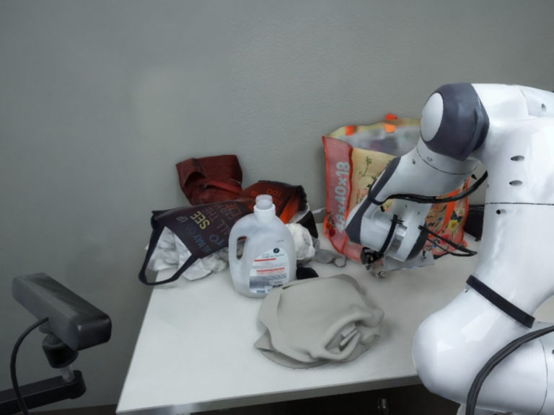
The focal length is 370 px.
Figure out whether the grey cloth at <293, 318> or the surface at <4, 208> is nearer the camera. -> the grey cloth at <293, 318>
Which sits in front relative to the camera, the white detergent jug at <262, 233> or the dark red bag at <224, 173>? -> the white detergent jug
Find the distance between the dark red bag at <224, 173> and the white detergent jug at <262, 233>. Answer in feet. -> 1.2 feet
